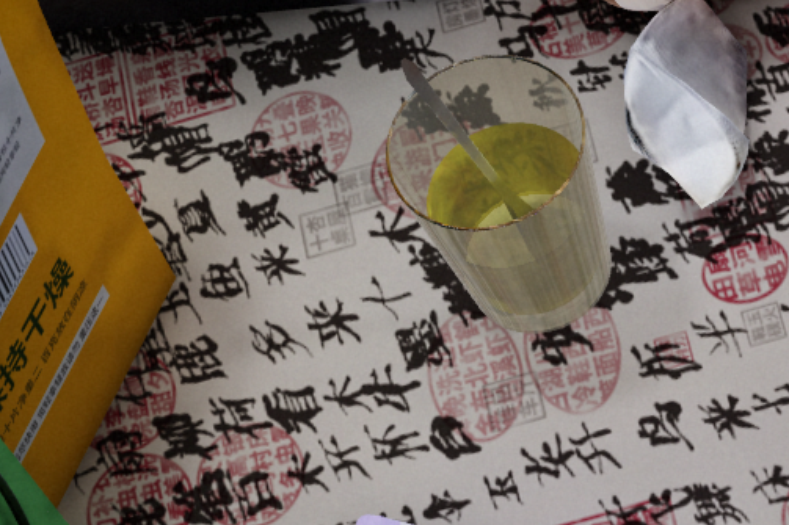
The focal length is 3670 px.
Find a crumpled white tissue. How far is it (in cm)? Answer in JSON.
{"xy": [684, 63], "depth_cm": 151.2}
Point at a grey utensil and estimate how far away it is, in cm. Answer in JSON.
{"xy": [418, 85], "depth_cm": 142.5}
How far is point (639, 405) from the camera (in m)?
1.45
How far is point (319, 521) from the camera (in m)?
1.46
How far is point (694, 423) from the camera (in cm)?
144.0
